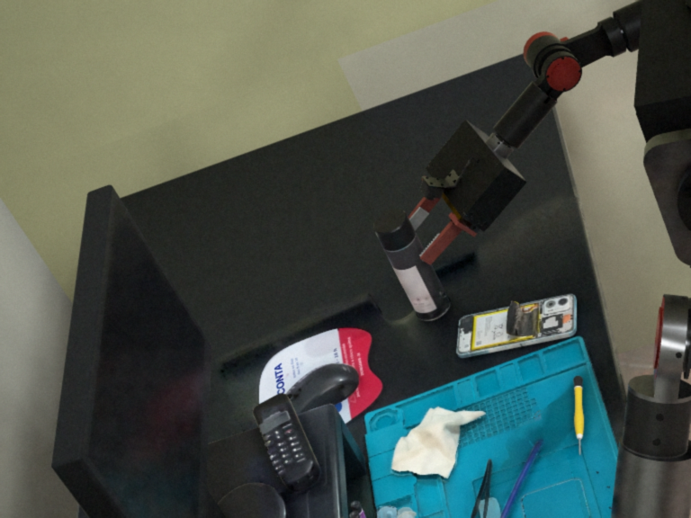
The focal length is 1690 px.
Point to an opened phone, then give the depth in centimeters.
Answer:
(533, 314), 224.7 centimeters

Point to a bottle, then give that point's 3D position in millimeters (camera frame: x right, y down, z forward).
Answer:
(408, 271), at (85, 16, 2273)

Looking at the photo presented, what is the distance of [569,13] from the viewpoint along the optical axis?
2.689 meters

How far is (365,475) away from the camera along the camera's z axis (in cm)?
216.2

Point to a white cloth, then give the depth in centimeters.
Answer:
(443, 436), 212.3 centimeters

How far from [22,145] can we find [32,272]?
233mm

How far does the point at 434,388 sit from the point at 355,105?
2.307 ft

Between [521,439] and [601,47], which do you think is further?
[601,47]

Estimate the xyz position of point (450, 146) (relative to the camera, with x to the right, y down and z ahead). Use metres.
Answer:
(0.142, -0.153, 2.289)

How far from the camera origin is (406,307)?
7.788 feet

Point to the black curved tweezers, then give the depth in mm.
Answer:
(488, 468), 2075 mm

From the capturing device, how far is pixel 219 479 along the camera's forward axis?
6.889ft

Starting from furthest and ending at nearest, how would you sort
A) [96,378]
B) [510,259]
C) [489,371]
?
[510,259]
[489,371]
[96,378]

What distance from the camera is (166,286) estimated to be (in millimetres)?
2022

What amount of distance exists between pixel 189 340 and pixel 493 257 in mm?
532

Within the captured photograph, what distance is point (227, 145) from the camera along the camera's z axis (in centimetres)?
282.4

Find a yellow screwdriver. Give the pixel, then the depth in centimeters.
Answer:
(578, 388), 210.7 centimeters

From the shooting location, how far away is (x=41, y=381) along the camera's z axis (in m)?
2.789

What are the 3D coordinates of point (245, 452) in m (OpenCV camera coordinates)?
(-0.126, 0.243, 2.118)

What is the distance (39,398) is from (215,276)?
0.393 meters

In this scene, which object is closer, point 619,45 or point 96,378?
point 96,378

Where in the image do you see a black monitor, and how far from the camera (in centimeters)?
[112, 447], 169.9 centimeters

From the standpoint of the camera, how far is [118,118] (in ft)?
9.124
